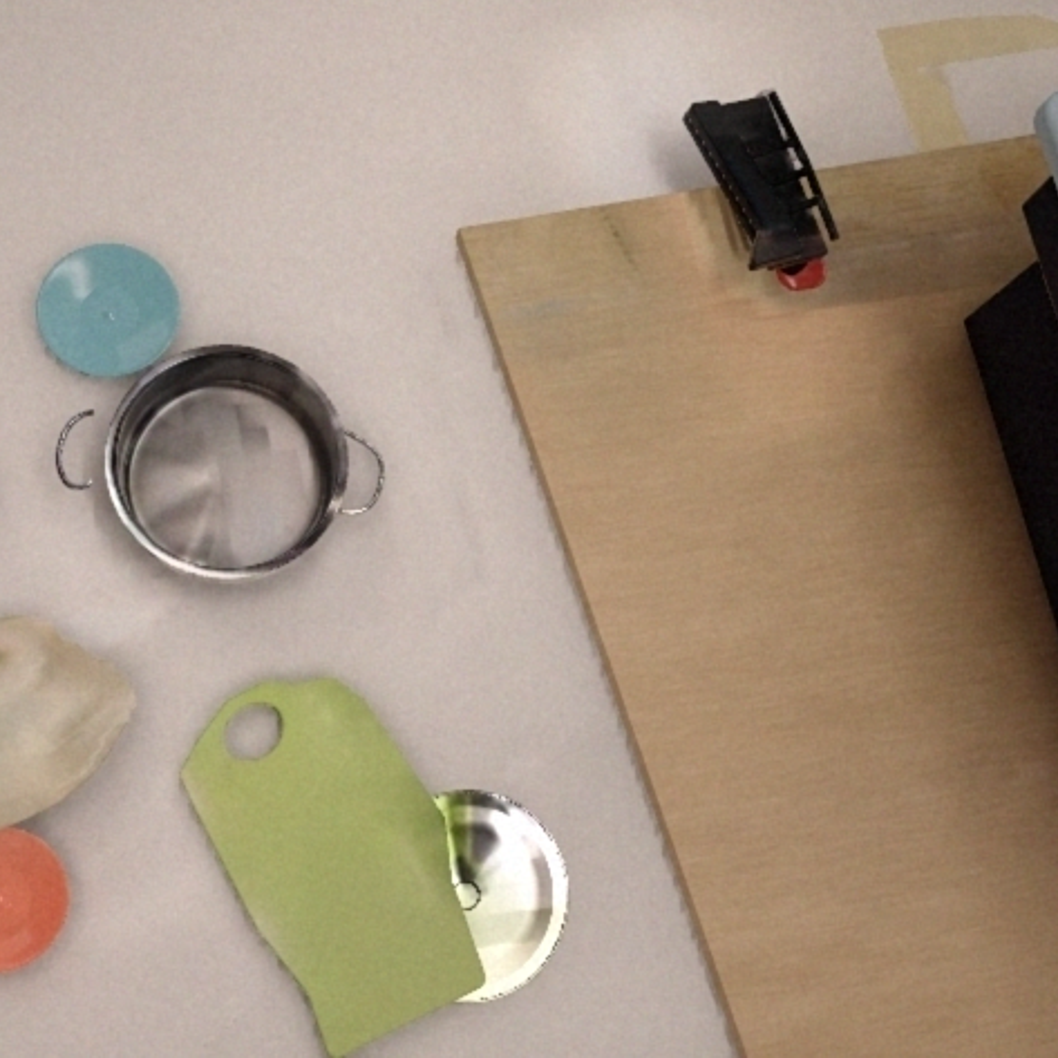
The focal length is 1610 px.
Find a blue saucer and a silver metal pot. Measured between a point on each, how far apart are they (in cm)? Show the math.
Blue saucer: at (106, 314), depth ≈ 68.3 cm
Silver metal pot: at (186, 486), depth ≈ 66.8 cm
Offset across the image ≈ 8.1 cm
Depth offset = 68.3 - 66.8 = 1.5 cm
Total distance = √(offset across the image² + depth offset²) = √(8.1² + 1.5²) = 8.2 cm
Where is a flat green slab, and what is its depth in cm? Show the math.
Pixel: (394, 938)
Edges: (253, 686), (423, 1015)
Size in the image = √((423 - 253)² + (1015 - 686)²) = 370 px
Physical size ≈ 14.3 cm
Depth = focal length · physical size / size in the image = 1610 · 14.3 / 370 = 62.2 cm
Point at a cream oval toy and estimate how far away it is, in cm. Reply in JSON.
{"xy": [34, 698], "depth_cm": 63.2}
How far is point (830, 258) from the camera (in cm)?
71.1
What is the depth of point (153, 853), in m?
0.633
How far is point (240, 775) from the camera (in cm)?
63.7
